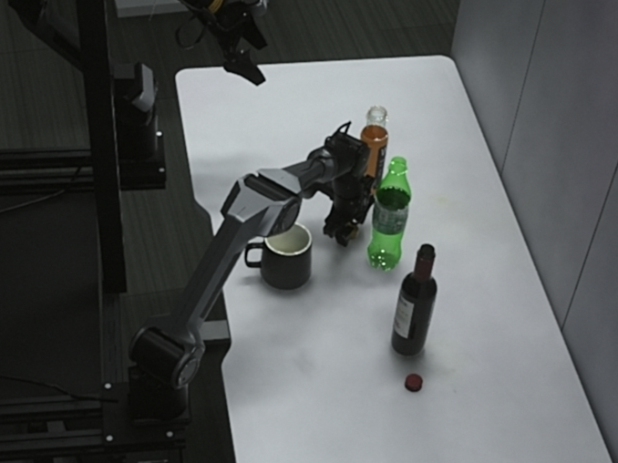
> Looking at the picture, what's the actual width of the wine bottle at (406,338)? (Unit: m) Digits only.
0.06
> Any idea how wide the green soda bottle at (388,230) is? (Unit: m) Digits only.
0.06
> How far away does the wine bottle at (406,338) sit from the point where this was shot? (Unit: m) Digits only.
2.05
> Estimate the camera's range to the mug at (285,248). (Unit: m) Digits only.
2.22
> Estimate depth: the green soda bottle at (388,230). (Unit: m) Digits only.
2.14
